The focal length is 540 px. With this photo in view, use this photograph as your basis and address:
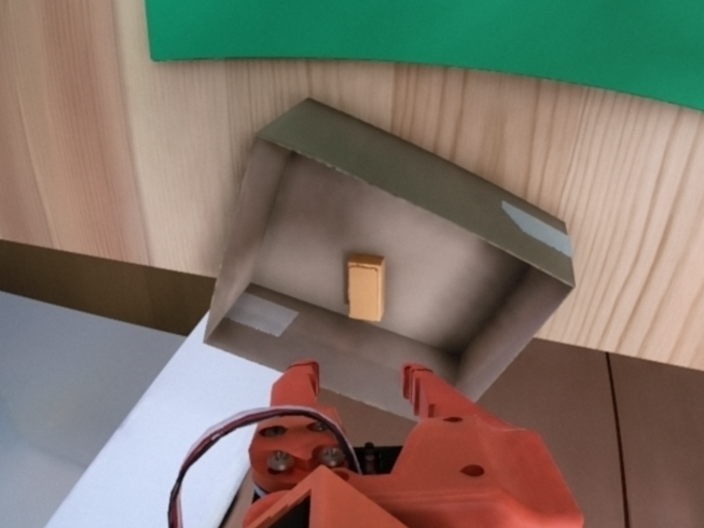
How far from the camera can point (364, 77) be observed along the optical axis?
0.732 feet

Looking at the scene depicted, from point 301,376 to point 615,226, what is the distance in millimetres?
155

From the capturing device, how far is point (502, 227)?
0.196 m

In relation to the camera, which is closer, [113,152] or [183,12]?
[183,12]

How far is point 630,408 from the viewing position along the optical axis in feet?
1.590

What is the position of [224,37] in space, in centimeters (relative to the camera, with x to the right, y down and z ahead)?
(-5.4, -9.9, 21.8)

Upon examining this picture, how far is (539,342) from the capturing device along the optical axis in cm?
57.4

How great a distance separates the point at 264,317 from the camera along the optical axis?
0.269 metres

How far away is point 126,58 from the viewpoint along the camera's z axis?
0.804ft

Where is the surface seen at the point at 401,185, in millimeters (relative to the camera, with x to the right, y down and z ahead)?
(18, -28, 192)

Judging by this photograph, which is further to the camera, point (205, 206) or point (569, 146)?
point (205, 206)

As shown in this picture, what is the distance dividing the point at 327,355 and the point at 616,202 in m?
0.151

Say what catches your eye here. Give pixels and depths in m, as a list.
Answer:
- beige toy brick (362, 276): 0.255 m

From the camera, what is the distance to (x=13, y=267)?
58.80 inches

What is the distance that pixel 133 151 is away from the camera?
272 mm

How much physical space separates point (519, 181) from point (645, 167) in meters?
0.056

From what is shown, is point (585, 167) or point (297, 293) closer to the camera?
point (585, 167)

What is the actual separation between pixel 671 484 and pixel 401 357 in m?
0.330
